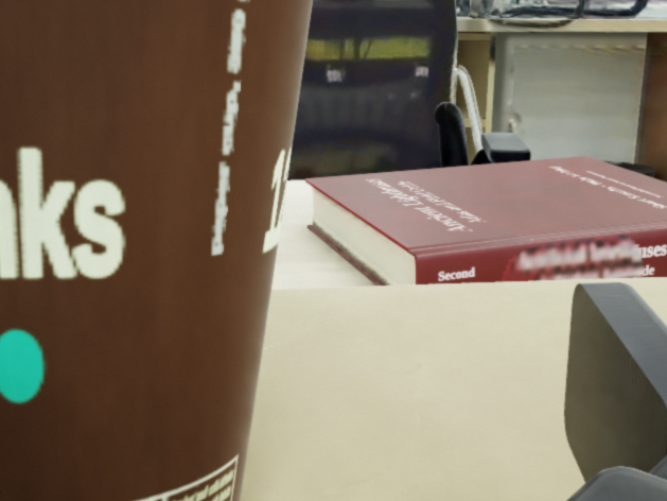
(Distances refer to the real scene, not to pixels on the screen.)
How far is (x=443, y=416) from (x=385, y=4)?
165.4cm

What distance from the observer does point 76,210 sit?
11.2 centimetres

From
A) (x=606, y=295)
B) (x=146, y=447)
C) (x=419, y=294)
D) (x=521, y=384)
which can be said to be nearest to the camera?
(x=606, y=295)

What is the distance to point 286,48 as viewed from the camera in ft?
0.425

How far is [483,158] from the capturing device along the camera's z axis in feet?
5.731

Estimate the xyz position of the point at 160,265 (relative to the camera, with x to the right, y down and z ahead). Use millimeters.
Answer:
(-23, 2, 119)

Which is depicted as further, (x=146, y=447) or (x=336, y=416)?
(x=336, y=416)

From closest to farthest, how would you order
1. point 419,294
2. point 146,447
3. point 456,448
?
point 146,447, point 456,448, point 419,294

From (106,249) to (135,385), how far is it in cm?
2.0

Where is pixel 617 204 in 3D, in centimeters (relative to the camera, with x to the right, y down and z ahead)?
(18.5, -3.0, 57.5)

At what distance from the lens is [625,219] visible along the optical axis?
54.0cm

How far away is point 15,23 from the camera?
0.343 ft

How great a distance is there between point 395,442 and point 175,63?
0.348 feet

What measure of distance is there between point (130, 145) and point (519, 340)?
15.6cm

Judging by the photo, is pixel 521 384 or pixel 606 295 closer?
pixel 606 295

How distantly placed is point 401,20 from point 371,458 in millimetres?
1675

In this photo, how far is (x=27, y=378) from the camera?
0.382 feet

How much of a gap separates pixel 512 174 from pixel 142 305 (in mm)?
565

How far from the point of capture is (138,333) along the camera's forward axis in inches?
4.73

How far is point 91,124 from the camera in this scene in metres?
0.110

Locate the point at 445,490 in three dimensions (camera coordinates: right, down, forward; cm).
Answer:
(2.2, 4.7, 17.3)

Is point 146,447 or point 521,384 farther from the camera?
point 521,384

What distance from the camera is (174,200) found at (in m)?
0.118
